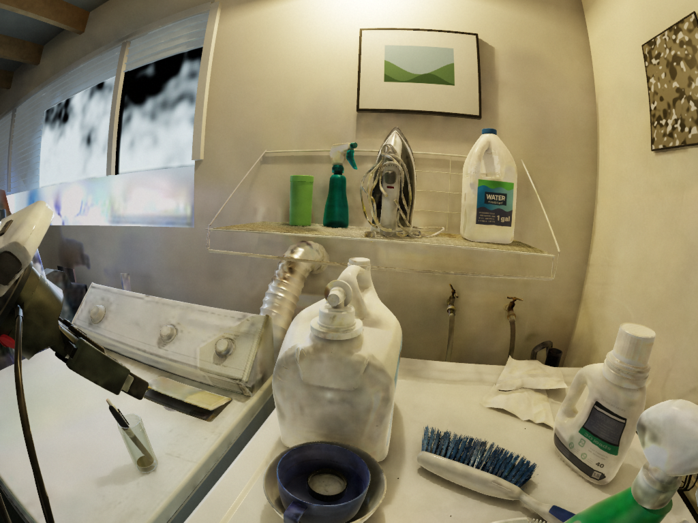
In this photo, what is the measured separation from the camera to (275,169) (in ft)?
3.215

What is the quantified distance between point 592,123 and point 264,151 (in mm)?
1074

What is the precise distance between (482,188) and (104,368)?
2.479 ft

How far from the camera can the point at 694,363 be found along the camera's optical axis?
0.331 metres

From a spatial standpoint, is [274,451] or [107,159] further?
[107,159]

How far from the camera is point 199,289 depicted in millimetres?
1118

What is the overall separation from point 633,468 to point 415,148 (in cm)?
92.8

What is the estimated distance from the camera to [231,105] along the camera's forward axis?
37.98 inches

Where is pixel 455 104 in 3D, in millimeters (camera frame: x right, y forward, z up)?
(310, 825, 456)

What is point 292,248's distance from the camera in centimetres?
89.2

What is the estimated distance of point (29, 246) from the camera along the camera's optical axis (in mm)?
141

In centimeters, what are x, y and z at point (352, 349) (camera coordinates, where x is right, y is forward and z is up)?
(0.4, 36.3, -10.1)

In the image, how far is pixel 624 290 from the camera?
0.625m

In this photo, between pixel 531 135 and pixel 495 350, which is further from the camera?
pixel 495 350

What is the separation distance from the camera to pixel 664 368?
0.417 m

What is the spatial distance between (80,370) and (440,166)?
928 millimetres
